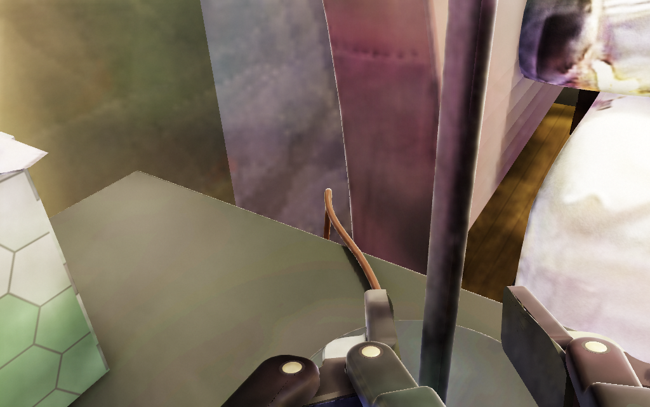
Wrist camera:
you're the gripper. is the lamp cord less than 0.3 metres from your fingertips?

Yes.

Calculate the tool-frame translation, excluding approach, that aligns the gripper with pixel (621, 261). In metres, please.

right 0.198; down 0.071

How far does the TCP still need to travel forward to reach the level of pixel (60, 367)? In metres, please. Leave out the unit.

0.048

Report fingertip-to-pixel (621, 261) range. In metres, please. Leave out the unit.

0.326

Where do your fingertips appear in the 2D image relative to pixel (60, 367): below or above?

Above.

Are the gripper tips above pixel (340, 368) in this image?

Yes.

